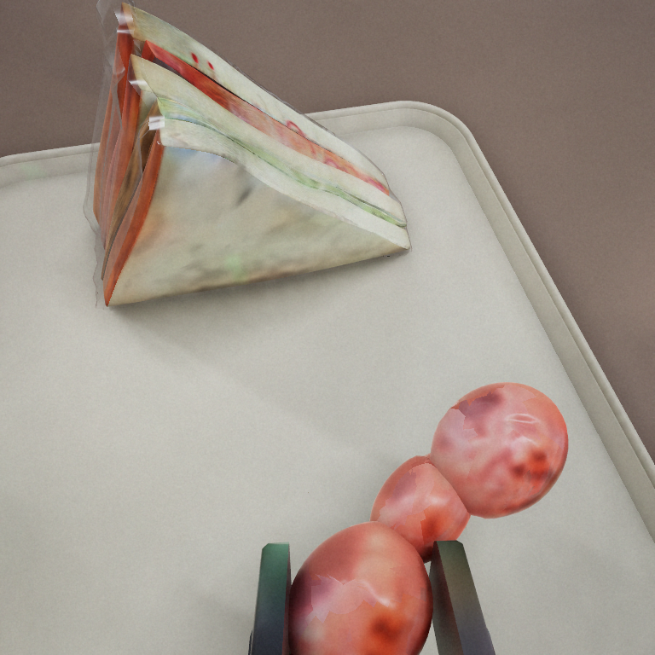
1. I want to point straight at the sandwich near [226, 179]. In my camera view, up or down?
Up.
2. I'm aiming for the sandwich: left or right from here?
Left.
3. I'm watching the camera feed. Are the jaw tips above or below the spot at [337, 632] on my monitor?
Above.
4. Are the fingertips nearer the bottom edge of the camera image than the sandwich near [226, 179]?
Yes.
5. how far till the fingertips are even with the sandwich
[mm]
About 70 millimeters.
